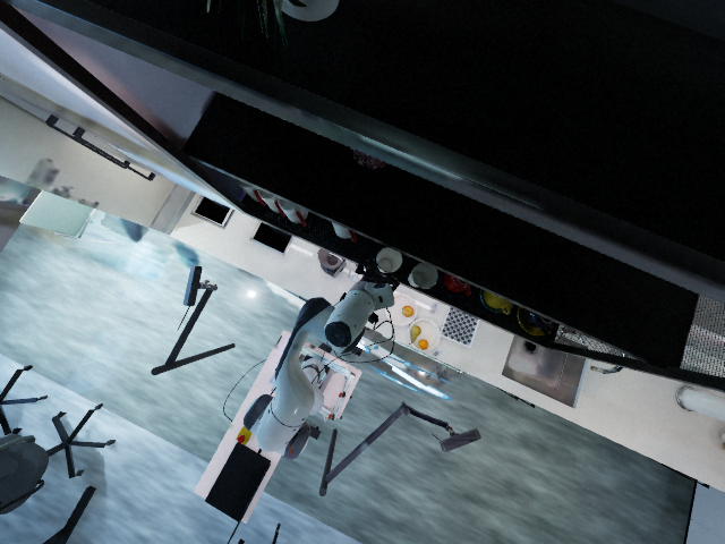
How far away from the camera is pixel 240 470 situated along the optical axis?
49.60 inches

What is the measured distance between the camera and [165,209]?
4.755 ft

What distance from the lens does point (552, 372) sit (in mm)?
1531

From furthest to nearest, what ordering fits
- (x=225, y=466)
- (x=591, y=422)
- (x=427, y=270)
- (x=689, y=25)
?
(x=591, y=422)
(x=225, y=466)
(x=427, y=270)
(x=689, y=25)

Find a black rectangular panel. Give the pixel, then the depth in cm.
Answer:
(242, 461), 126.7 cm

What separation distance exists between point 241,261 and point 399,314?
116.7 cm

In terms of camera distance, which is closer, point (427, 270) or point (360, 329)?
point (360, 329)

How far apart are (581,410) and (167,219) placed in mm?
3078

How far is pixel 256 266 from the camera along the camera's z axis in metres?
1.479

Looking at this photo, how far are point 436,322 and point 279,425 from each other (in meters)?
1.149

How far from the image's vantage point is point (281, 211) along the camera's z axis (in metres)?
0.771

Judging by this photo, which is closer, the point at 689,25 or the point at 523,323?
the point at 689,25

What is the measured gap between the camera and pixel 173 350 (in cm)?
92.9

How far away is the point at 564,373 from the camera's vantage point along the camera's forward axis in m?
1.509

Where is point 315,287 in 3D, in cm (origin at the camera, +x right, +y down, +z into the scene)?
(-32.8, 10.7, 146.1)

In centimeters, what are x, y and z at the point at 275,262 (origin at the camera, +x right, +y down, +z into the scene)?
(-61.4, -6.8, 148.5)

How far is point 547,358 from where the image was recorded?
154.5 cm

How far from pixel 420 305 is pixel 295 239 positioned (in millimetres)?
1004

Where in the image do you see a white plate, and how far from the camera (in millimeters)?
(426,325), 1426 millimeters
